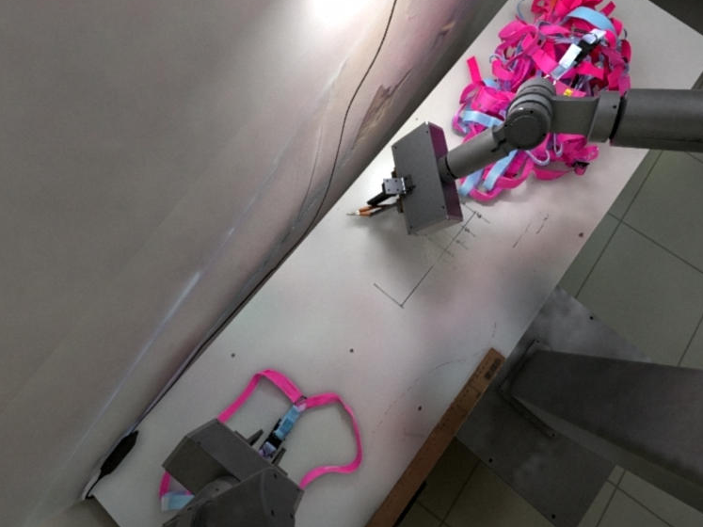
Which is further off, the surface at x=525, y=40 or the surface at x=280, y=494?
The surface at x=525, y=40
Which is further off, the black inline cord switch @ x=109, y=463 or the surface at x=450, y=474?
The surface at x=450, y=474
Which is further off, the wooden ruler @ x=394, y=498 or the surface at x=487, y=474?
The surface at x=487, y=474
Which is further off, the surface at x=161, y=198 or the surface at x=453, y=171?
The surface at x=453, y=171
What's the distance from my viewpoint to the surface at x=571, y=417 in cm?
Approx. 59.7 cm
